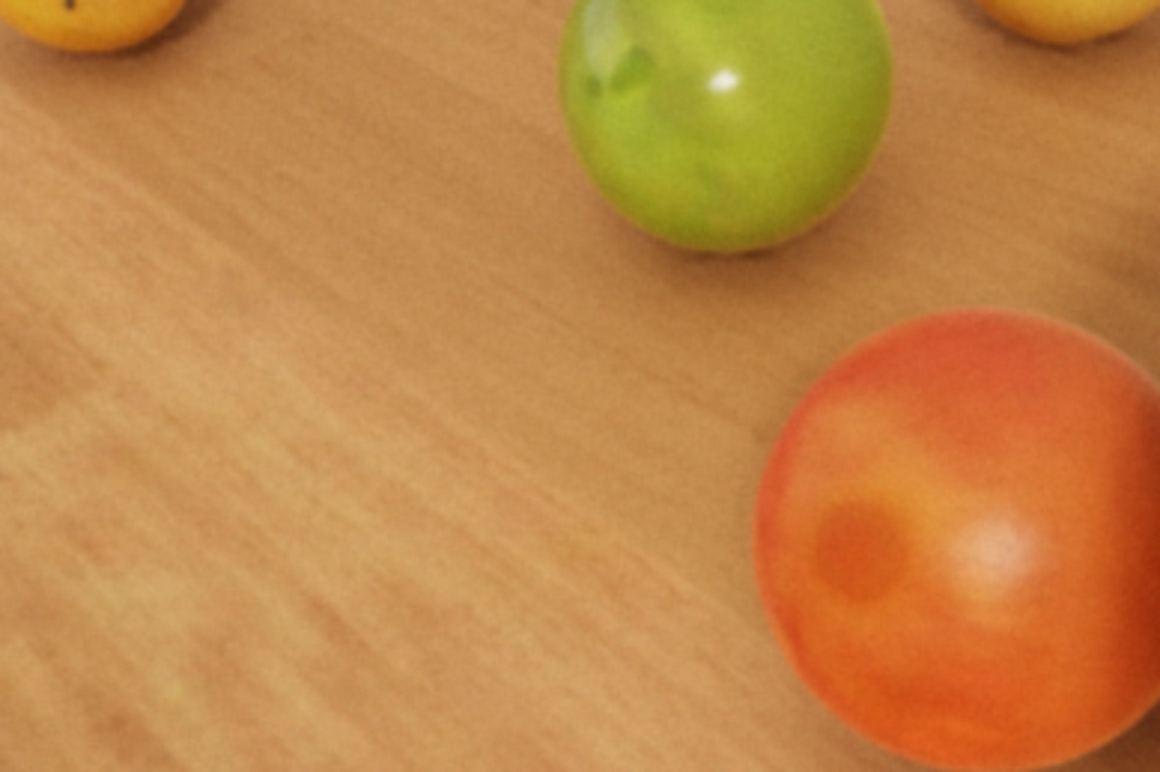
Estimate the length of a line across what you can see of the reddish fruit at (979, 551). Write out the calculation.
Actual size ≈ 7.6 cm
Endpoints: (882, 747), (1089, 334)
Size in the image = √((1089 - 882)² + (747 - 334)²) = 462 px
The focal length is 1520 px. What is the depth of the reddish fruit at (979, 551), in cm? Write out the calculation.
Distance from the camera = focal length × actual size / size in the image = 1520 × 7.6 / 462 = 25.0 cm
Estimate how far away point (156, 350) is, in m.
0.391
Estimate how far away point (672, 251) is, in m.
0.407
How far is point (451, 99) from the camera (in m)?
0.472
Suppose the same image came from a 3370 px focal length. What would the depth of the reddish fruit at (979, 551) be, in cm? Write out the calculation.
Distance from the camera = focal length × actual size / size in the image = 3370 × 7.6 / 462 = 55.4 cm
